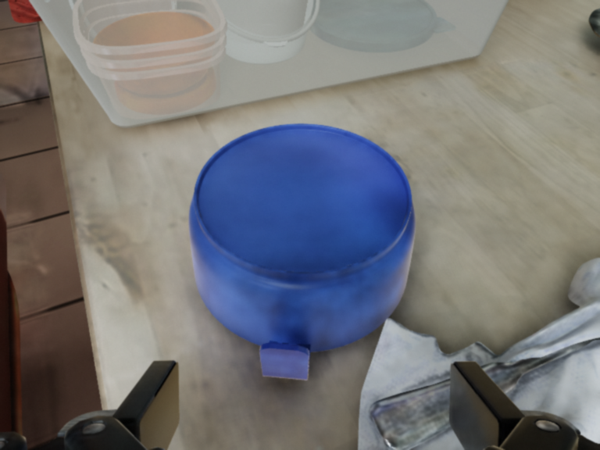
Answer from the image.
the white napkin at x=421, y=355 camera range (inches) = 8
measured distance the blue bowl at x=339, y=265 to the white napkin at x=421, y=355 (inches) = 2
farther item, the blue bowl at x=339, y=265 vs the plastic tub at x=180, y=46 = plastic tub
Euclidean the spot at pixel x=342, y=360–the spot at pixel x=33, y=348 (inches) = 48
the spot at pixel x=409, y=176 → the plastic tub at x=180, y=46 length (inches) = 6
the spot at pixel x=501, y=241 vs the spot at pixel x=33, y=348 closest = spot at pixel x=501, y=241
